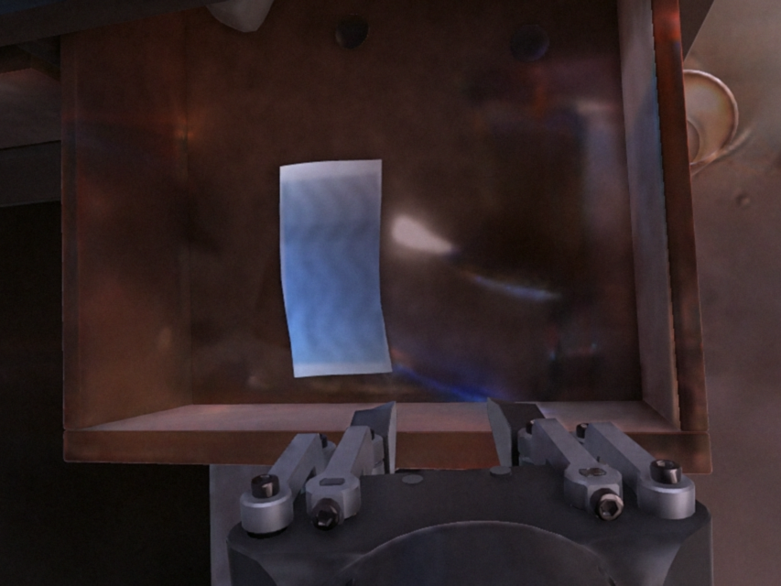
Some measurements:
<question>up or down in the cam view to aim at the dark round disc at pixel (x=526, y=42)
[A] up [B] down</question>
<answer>[A]</answer>
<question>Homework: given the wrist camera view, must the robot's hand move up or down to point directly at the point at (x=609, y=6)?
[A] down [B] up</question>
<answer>[B]</answer>
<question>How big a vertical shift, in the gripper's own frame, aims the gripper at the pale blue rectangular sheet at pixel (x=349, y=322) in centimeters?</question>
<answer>Up 0.6 cm.</answer>
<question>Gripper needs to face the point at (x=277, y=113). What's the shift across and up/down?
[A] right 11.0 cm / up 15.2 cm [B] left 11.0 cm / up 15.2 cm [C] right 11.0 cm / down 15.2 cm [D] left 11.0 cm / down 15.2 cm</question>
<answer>[B]</answer>
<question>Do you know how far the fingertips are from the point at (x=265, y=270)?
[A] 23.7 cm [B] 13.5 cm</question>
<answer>[A]</answer>
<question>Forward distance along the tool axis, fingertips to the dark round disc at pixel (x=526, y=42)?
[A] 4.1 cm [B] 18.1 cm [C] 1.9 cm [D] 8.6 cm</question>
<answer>[B]</answer>
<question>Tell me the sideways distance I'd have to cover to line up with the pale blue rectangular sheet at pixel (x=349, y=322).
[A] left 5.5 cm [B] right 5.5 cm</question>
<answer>[A]</answer>
